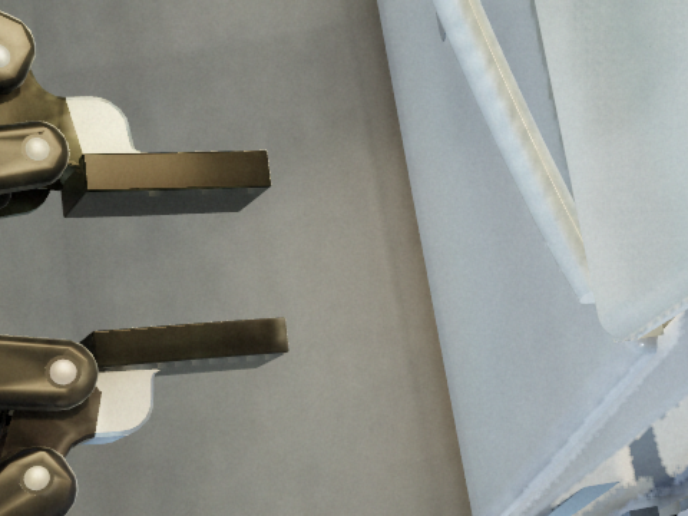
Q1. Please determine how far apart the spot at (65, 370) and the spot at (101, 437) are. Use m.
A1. 0.016

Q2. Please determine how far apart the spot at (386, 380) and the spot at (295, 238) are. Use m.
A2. 0.121

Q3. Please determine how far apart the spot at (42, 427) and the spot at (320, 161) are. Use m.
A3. 0.912

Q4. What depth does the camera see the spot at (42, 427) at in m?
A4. 0.293

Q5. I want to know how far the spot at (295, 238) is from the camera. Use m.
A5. 1.186

